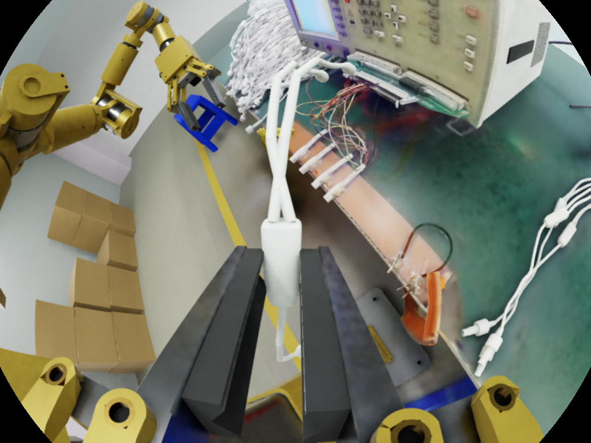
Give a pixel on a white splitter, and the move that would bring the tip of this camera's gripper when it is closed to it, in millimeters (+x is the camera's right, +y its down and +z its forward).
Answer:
(280, 265), offset (-1, -3, -3)

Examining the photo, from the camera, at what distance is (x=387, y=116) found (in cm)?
35.2

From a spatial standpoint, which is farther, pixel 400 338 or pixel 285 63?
pixel 400 338

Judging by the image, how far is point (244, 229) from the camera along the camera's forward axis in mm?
1452

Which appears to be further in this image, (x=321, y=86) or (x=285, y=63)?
(x=285, y=63)

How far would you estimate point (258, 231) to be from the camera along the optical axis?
4.558ft

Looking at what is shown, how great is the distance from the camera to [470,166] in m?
0.259

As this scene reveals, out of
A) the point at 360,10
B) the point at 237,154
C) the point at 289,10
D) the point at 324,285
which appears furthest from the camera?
the point at 237,154

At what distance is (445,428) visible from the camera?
19 millimetres

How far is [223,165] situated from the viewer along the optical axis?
1.803 metres

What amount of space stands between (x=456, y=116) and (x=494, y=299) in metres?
0.227

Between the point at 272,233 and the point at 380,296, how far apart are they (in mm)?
960

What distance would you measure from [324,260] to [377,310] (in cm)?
95.8

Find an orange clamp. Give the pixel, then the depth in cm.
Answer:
(416, 328), 25.5 cm

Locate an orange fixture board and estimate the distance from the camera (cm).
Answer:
[339, 187], 34.0 cm

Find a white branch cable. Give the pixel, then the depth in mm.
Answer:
(273,108), 92 mm

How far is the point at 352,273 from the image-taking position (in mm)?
1038

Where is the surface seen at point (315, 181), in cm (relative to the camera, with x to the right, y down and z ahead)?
(3.2, -6.5, 36.3)

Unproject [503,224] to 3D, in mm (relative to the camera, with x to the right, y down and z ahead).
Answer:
(280, 4, 215)

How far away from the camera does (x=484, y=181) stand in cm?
24.3

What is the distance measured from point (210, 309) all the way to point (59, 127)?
18.86 inches
